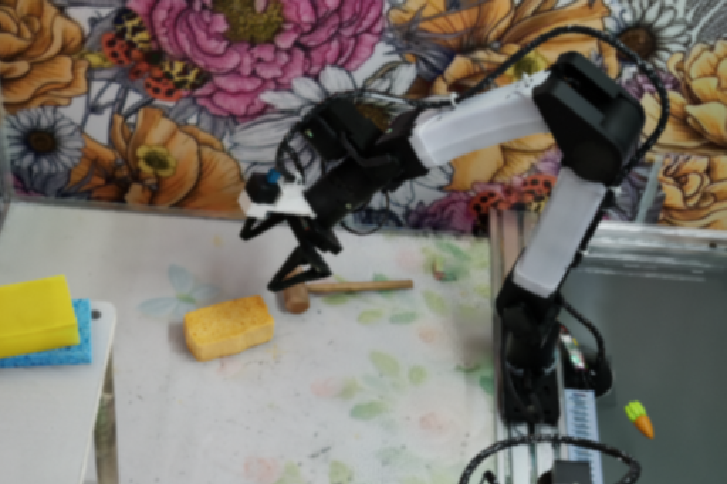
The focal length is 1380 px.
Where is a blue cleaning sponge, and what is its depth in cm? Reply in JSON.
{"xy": [67, 355], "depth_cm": 128.1}
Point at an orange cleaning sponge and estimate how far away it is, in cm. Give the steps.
Location: (253, 322)
Edges: (186, 340), (271, 316)
Apparent size = √((271 − 186)² + (340 − 316)²) = 88 px
Actual size ≈ 11.5 cm
Depth = focal length × actual size ÷ apparent size = 1380 × 11.5 ÷ 88 = 180.3 cm
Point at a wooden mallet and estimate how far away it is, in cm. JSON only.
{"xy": [294, 294], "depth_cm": 182.4}
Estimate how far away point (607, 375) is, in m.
1.829
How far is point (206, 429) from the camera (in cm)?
169.8
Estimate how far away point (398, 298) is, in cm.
187.2
